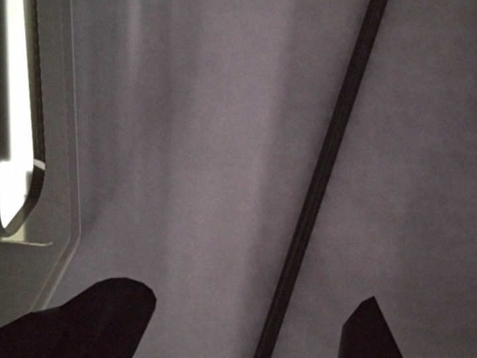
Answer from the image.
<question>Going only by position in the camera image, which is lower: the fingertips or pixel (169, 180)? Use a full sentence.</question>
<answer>In the camera image, the fingertips appear lower than pixel (169, 180).</answer>
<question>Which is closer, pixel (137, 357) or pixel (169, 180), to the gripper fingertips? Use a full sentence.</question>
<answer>Given pixel (137, 357) and pixel (169, 180), the closer one to the gripper is pixel (169, 180).</answer>
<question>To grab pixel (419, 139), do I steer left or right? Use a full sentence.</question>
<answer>Horizontally, pixel (419, 139) is offset from the gripper to the right.</answer>
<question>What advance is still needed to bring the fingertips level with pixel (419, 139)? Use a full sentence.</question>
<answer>Along the tool axis, pixel (419, 139) sits beyond the tool tip by 7.3 cm.</answer>
